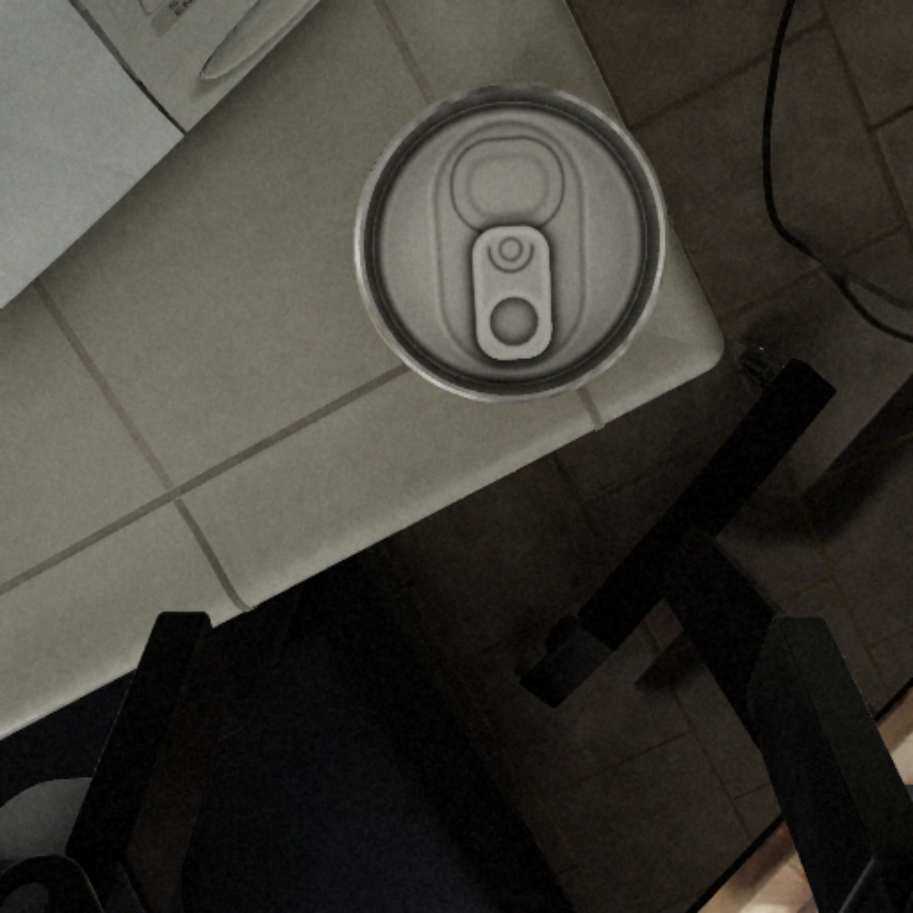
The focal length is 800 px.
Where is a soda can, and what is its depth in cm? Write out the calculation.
Location: (459, 230)
Edges: (397, 355), (625, 127)
Apparent span = sqrt((625 - 397)^2 + (355 - 127)^2) = 322 px
Physical span: about 5.6 cm
Depth = focal length * physical span / apparent span = 800 * 5.6 / 322 = 13.9 cm
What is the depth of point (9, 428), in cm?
30.1
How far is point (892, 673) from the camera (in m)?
1.35
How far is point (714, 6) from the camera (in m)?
1.11
